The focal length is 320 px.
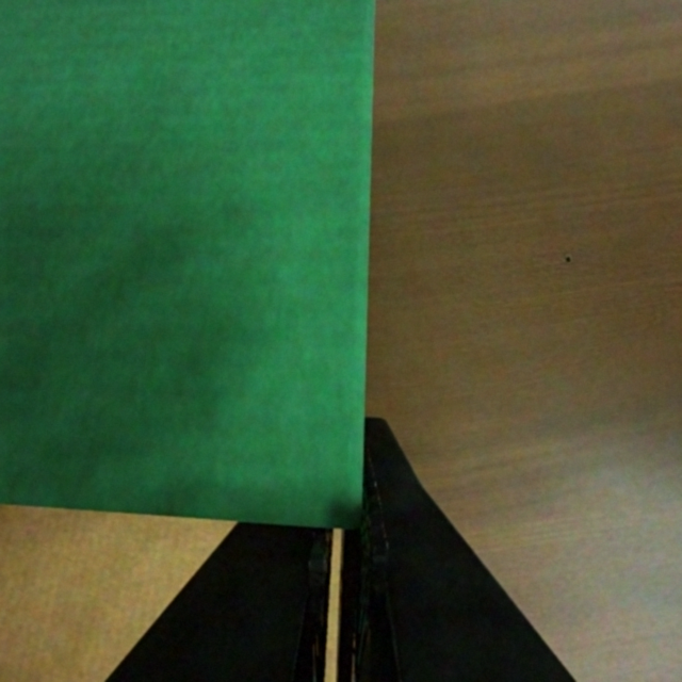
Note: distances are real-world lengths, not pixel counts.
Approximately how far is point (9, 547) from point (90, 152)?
212mm

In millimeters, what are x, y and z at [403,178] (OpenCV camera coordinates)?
(44, -115, 225)

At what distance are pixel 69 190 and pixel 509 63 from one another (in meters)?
0.325

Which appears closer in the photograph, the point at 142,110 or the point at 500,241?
the point at 142,110

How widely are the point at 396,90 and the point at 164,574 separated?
1.141ft

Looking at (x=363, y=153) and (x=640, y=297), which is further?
(x=640, y=297)

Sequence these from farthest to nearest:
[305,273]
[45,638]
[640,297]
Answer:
[640,297] > [45,638] > [305,273]

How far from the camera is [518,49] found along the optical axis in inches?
10.03

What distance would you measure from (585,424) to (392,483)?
0.172 m

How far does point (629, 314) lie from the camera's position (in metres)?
0.193

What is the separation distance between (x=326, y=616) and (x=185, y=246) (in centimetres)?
8.3

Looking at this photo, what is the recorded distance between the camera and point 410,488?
0.060m

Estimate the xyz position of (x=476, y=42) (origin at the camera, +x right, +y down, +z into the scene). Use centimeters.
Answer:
(11.0, -24.3, 25.9)

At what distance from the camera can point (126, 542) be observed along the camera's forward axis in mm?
161

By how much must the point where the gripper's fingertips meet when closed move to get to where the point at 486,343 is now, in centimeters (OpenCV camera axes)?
(8.4, -2.6, 9.4)

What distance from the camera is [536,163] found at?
0.225 m

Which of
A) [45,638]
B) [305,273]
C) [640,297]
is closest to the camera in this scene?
[305,273]

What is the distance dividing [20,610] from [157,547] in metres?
0.071

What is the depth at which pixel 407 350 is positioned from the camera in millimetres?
192

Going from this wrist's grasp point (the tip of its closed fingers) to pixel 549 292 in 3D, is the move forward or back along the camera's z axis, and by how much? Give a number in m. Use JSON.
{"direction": "forward", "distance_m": 0.101}

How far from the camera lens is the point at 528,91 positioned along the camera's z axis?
0.243 m

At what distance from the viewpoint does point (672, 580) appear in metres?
0.156

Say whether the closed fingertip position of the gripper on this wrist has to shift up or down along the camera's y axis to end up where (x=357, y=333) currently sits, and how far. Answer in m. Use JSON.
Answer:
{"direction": "up", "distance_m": 0.029}

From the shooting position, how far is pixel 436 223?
0.215m

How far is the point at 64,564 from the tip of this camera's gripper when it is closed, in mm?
177

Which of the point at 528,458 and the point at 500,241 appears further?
the point at 500,241

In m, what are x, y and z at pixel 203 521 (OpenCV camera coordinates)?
(-0.070, 0.091, 0.161)
